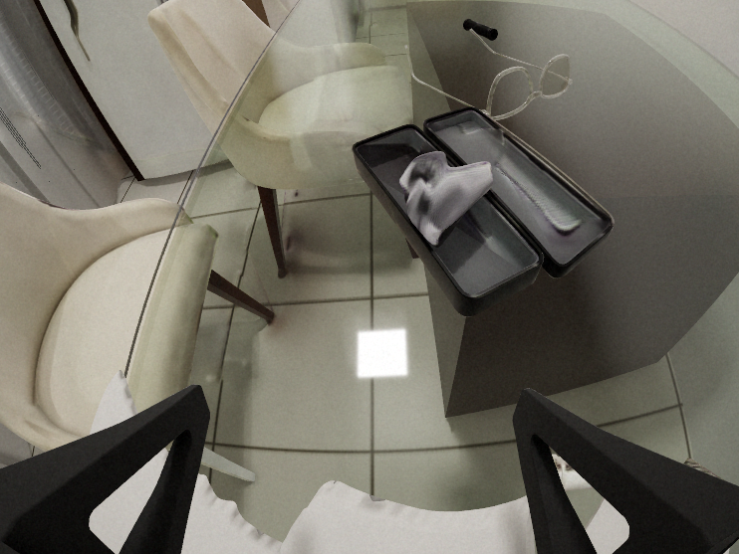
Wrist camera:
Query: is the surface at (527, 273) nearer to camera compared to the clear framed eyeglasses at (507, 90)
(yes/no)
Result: Yes
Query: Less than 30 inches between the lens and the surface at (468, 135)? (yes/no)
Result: Yes
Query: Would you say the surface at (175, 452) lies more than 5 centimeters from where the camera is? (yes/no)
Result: Yes
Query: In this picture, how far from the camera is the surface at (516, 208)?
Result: Around 24.5 centimeters
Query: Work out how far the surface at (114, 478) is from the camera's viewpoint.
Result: Around 5.6 centimeters
